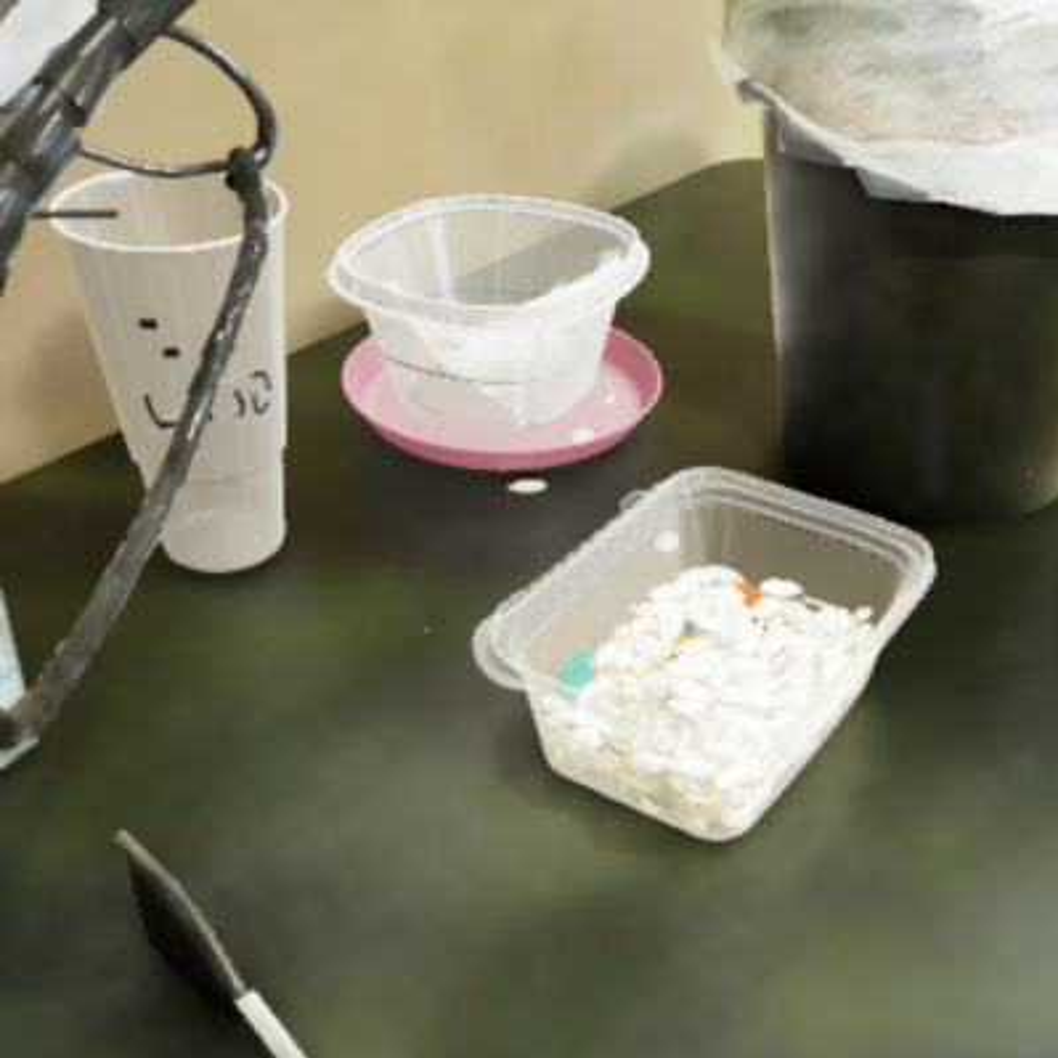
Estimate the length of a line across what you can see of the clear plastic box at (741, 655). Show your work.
Real span ≈ 13.4 cm
Opposite edges: (597, 535), (832, 731)
Span in pixels = √((832 - 597)² + (731 - 535)²) = 306 px
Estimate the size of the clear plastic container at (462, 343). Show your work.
Real span ≈ 15.4 cm
Opposite edges: (331, 288), (609, 328)
Span in pixels = √((609 - 331)² + (328 - 288)²) = 281 px
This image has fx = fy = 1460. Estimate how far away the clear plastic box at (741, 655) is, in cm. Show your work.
Distance = focal length × real span / span in pixels = 1460 × 13.4 / 306 = 63.9 cm
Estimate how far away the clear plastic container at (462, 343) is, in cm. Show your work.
Distance = focal length × real span / span in pixels = 1460 × 15.4 / 281 = 80.0 cm
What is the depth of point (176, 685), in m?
0.647
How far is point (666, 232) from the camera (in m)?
1.100
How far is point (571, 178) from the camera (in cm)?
107.4
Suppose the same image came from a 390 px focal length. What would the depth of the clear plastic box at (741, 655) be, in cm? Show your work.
Distance = focal length × real span / span in pixels = 390 × 13.4 / 306 = 17.1 cm
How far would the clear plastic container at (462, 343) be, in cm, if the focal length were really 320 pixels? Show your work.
Distance = focal length × real span / span in pixels = 320 × 15.4 / 281 = 17.5 cm
